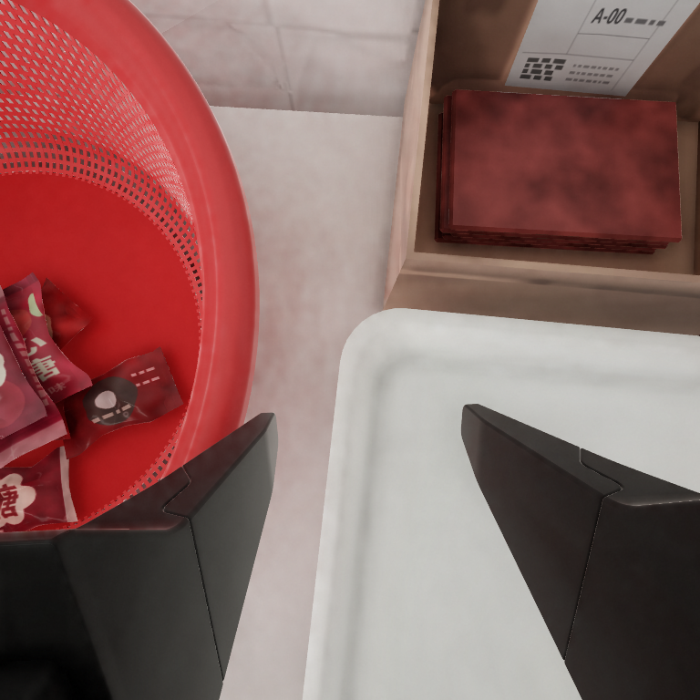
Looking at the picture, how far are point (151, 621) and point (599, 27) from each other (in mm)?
302

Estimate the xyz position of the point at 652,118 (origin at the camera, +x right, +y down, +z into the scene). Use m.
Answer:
(0.188, -0.143, 0.237)

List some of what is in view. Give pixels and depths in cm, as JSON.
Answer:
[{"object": "red candy packet", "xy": [147, 401], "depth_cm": 22.4}, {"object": "dark red block", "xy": [538, 180], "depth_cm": 23.2}]

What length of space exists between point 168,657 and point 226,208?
0.413 ft

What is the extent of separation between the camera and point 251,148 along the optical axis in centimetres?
26.2

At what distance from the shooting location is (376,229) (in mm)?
256

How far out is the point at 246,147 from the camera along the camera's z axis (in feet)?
0.860

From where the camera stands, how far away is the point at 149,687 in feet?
0.156

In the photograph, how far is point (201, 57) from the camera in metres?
0.252

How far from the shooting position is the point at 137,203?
0.815 feet

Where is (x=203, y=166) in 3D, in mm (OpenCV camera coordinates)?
(-53, -66, 137)

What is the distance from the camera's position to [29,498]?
216 millimetres

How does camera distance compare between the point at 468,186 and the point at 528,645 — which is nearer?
the point at 528,645

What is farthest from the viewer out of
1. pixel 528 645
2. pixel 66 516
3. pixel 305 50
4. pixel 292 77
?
pixel 292 77

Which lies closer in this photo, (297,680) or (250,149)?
(297,680)

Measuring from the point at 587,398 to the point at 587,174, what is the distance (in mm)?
152

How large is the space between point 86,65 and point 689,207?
14.16 inches

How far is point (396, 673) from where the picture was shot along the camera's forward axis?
150 millimetres
